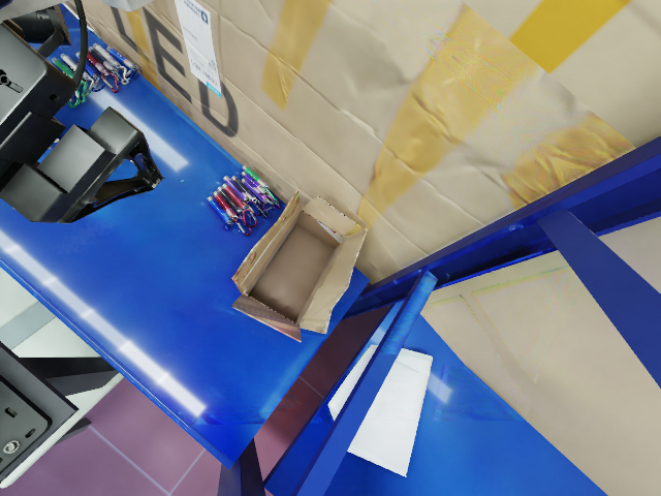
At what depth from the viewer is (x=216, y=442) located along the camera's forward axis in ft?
1.30

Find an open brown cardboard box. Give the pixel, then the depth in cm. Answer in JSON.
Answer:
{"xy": [308, 277], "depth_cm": 53.1}

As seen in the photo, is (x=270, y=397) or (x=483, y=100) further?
(x=270, y=397)

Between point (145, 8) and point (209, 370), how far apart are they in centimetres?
60.2

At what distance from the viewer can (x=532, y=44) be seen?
21.1 centimetres

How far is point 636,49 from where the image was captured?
0.18 m

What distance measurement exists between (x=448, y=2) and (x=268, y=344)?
492mm

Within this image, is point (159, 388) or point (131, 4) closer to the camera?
point (131, 4)

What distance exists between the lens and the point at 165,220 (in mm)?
488

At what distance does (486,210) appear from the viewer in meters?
0.33

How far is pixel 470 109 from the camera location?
266mm

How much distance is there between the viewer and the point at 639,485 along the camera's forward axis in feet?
1.56

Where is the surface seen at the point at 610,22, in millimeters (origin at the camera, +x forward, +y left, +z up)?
(183, -193, 155)

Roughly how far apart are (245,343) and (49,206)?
0.38m

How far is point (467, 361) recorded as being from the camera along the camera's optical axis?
561 mm

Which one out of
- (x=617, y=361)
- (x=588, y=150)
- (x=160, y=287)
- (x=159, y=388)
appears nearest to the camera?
(x=588, y=150)

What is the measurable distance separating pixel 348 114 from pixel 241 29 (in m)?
0.18

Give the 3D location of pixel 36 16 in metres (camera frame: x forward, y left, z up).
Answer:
(0.325, 0.359, 0.283)
